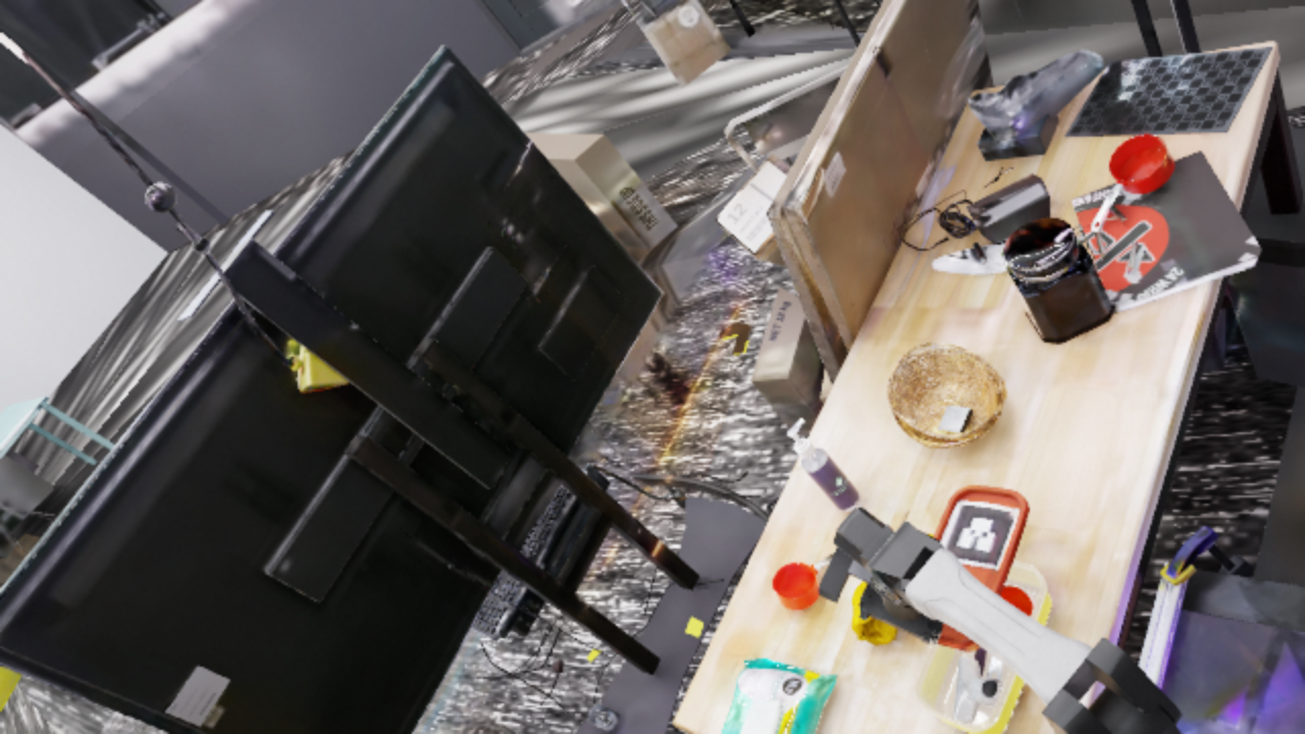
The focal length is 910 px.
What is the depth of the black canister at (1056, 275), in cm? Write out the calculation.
True size: about 20.7 cm
Opposite edges: (1031, 221), (1083, 334)
Size in pixels = sqrt((1083 - 1031)^2 + (334 - 221)^2) = 124 px
Depth = focal length * true size / size in pixels = 910 * 20.7 / 124 = 151.9 cm
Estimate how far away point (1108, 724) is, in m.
0.836
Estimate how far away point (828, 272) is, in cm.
167.6
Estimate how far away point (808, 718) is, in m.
1.317
